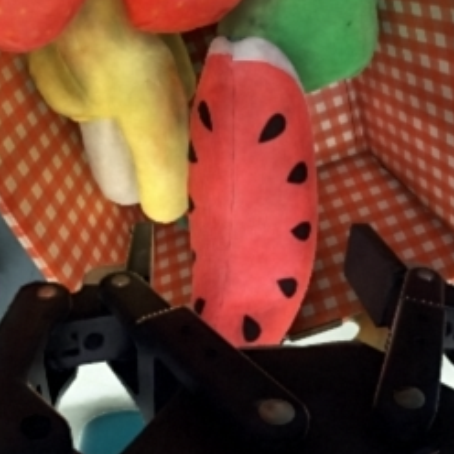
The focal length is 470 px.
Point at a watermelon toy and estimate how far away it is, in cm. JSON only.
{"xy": [237, 180], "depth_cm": 16.1}
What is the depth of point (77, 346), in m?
0.114
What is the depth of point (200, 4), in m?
0.151
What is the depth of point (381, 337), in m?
0.168
